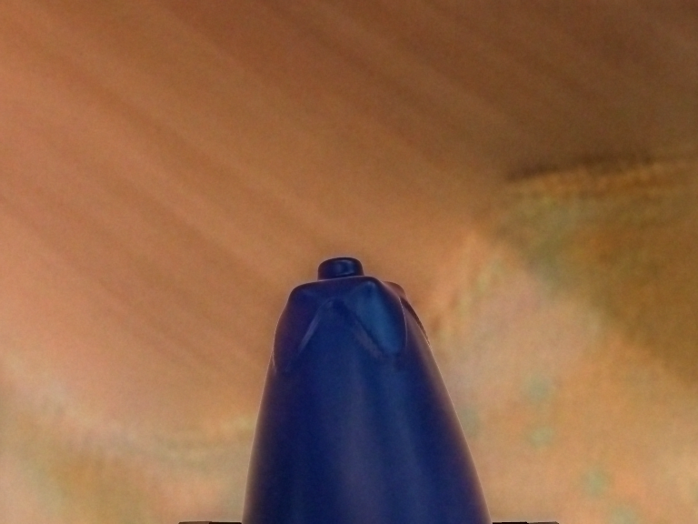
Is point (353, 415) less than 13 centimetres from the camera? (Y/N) Y
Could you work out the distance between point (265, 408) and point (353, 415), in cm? 1.4
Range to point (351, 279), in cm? 7.1
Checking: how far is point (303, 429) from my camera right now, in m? 0.061
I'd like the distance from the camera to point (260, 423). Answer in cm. 6.8
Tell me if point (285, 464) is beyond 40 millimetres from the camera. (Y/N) Y
